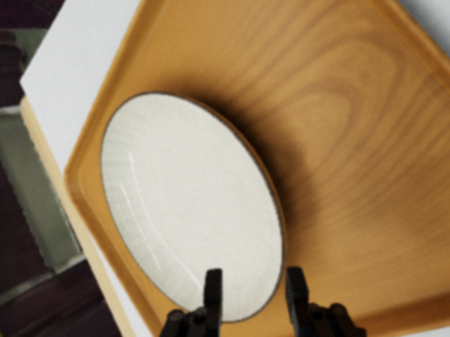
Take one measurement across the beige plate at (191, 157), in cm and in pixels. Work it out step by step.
Actual size ≈ 18.0 cm
Opposite edges: (138, 93), (250, 318)
Size in pixels = √((250 − 138)² + (318 − 93)²) = 251 px
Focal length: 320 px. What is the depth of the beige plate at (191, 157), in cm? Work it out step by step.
Depth = focal length × actual size / size in pixels = 320 × 18.0 / 251 = 22.9 cm
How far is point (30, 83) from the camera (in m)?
0.387
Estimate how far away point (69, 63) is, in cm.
32.4
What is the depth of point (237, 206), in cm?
22.7
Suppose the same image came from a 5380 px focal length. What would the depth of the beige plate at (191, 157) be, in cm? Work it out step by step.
Depth = focal length × actual size / size in pixels = 5380 × 18.0 / 251 = 385.8 cm
